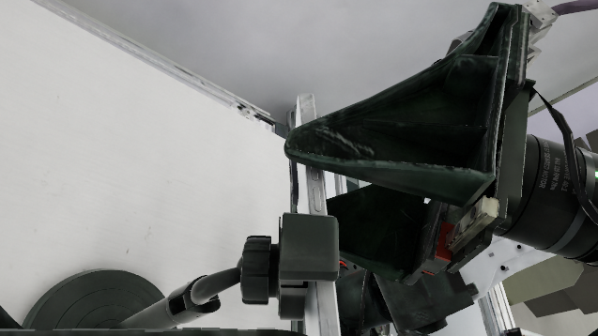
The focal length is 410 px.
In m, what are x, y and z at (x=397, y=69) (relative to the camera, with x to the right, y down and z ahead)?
(0.144, -0.143, 0.591)

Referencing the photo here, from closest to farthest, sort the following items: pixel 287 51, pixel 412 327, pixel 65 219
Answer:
pixel 65 219 < pixel 412 327 < pixel 287 51

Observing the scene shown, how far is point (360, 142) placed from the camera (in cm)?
17.1

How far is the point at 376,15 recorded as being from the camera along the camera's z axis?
20.31 inches

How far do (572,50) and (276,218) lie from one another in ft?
1.556

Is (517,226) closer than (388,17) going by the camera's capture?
Yes

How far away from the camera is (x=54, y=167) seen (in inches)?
13.65

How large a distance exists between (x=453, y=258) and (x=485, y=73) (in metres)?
0.097

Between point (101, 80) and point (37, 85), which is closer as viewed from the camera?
point (37, 85)

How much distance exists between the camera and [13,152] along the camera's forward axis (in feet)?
1.084

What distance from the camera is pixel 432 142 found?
0.167 m

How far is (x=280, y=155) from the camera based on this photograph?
1.807 ft

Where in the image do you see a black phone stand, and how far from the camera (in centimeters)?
[314,251], 15.1 centimeters

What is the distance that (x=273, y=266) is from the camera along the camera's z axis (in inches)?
6.87

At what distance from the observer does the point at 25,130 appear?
0.344m

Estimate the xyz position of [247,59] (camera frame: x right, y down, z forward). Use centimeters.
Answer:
(-7.2, -15.2, 57.1)

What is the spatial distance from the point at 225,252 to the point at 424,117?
0.977ft

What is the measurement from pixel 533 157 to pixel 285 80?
1.467ft
